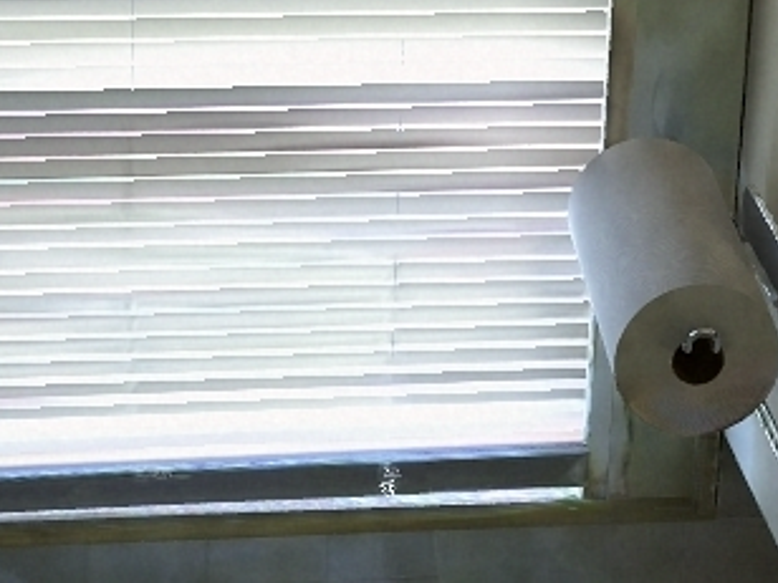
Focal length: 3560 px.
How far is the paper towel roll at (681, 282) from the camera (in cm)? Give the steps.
Actual span: about 13.2 cm
Edge pixels: (593, 312), (749, 260)
Span in the image = sqrt((749 - 593)^2 + (312 - 260)^2) = 164 px
Distance from the camera = focal length * actual span / span in the image = 3560 * 13.2 / 164 = 286.5 cm
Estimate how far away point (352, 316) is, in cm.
312.7
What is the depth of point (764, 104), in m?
3.04
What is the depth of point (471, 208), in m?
3.10
